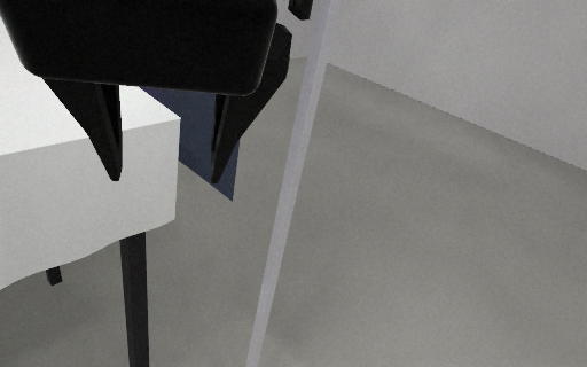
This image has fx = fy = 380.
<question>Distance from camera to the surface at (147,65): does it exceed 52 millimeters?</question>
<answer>Yes</answer>
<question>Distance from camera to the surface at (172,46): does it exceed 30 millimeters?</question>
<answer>Yes</answer>
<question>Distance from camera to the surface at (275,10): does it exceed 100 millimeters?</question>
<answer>No</answer>
